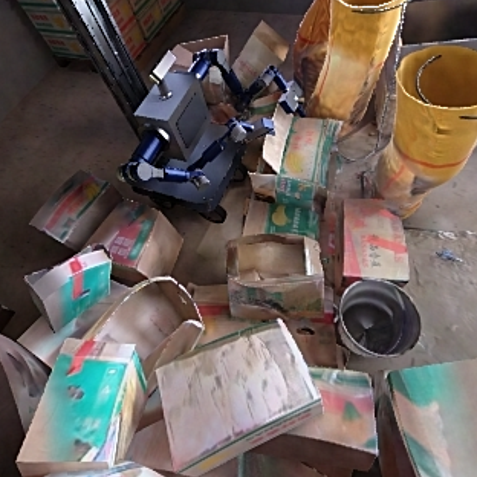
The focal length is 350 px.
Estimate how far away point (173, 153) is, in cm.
163.7
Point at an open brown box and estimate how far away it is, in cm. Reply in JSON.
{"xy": [282, 283], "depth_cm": 141.8}
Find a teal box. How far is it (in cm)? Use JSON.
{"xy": [90, 416], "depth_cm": 98.4}
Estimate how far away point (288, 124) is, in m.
1.89
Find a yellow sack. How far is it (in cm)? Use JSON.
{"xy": [462, 80], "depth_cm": 129.8}
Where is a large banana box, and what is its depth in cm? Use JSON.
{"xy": [240, 384], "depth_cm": 102.2}
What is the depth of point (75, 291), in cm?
149.8
